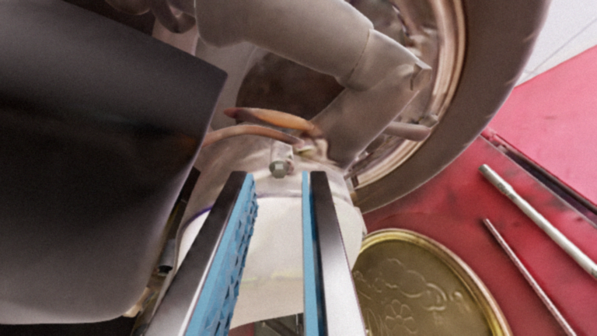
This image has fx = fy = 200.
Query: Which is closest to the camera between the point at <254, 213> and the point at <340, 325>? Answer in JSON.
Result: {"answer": "point at <340, 325>"}
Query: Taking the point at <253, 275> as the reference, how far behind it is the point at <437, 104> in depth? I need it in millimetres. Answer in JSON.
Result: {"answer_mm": 110}
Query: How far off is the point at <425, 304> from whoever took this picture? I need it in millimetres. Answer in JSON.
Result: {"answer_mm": 281}
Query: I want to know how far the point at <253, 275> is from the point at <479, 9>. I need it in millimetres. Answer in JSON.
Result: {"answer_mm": 237}
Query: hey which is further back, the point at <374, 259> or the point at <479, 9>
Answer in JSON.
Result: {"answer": "point at <374, 259>"}
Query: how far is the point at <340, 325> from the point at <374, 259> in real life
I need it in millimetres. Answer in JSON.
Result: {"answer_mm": 389}
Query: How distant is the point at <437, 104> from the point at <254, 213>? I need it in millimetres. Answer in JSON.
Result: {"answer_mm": 232}
